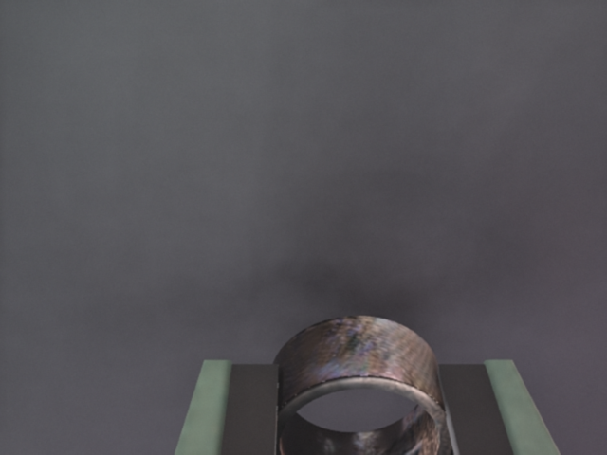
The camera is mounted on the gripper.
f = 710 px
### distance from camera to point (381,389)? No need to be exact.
Somewhere near 10 centimetres.

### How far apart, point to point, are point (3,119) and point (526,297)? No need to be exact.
That's roughly 10 centimetres.

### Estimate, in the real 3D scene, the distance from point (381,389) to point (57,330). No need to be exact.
approx 7 centimetres

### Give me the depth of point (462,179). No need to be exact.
It's roughly 12 centimetres from the lens.

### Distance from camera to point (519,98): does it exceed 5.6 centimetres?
yes

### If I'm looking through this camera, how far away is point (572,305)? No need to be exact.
14 centimetres, roughly.

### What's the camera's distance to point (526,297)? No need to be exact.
About 14 centimetres from the camera.

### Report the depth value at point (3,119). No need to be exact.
Maybe 12 centimetres.

